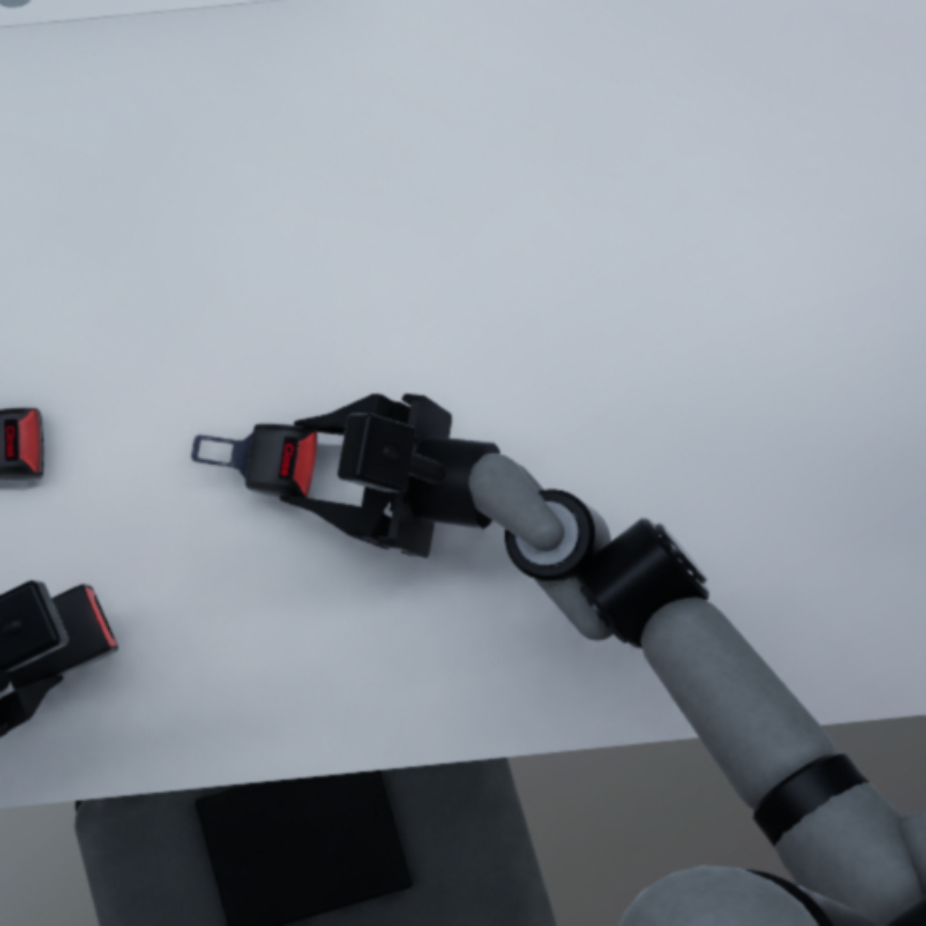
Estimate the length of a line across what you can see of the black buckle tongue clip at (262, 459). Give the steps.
Actual span ≈ 8.8 cm
Endpoints: (191, 453), (314, 464)
Span in the image = √((314 − 191)² + (464 − 453)²) = 123 px
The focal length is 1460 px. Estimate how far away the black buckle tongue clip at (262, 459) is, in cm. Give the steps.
Depth = focal length × actual span / span in the image = 1460 × 8.8 / 123 = 104.5 cm
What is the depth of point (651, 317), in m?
1.068
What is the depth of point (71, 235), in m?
1.083
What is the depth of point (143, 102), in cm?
109.7
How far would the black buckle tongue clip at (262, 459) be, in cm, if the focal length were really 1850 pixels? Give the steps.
Depth = focal length × actual span / span in the image = 1850 × 8.8 / 123 = 132.4 cm
